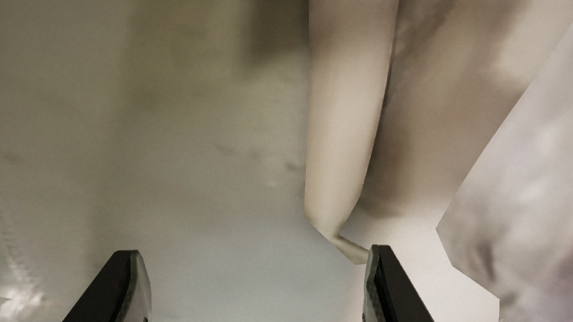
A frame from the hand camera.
How far off is the spot at [494, 289] from whoever took this picture in metres? Reply in plain English.
Maybe 0.118m.
please estimate depth for the spot at [383, 69]
I need it in metres. Reply in plain English.
0.136m, roughly.
What's the distance to the spot at [510, 231] from the camera position in metres? Reply in plain English.
Looks like 0.103m.
Which sits in front relative to the camera, the spot at [307, 200] or the spot at [354, 45]? Reply in plain English.
The spot at [354, 45] is closer to the camera.
